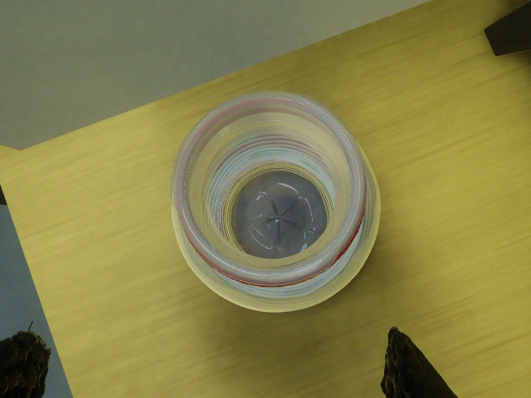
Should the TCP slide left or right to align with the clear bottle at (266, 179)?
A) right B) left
A)
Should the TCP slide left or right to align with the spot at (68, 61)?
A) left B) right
A)
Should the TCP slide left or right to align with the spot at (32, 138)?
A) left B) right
A)
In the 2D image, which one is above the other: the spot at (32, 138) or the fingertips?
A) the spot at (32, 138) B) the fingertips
A)
